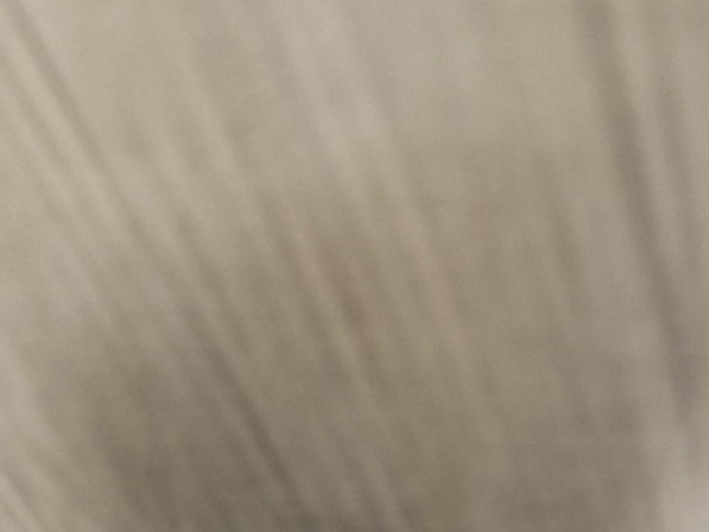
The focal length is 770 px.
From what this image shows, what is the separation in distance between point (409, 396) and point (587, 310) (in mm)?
29

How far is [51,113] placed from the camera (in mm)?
97

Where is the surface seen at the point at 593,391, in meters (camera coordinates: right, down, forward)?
(0.036, 0.019, 0.116)

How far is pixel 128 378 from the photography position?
0.380 feet

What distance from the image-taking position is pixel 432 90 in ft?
0.311

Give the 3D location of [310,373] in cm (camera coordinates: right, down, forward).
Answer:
(-0.7, 1.6, 11.5)

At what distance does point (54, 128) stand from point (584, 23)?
6.7cm

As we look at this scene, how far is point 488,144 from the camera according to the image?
9.8 centimetres

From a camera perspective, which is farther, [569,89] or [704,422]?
[704,422]

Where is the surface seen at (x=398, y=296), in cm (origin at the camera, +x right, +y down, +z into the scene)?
(0.6, 0.4, 10.8)

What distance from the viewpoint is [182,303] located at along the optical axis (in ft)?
0.360

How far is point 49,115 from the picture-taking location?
97 millimetres

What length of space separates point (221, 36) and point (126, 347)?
0.048 meters

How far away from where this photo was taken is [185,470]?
0.124 meters

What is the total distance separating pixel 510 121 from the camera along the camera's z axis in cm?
9.6

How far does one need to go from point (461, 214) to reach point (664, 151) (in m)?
0.027

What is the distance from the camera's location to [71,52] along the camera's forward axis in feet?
0.307

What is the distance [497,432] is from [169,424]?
51 mm

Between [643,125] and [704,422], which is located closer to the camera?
[643,125]

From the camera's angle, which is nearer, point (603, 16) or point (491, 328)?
point (603, 16)
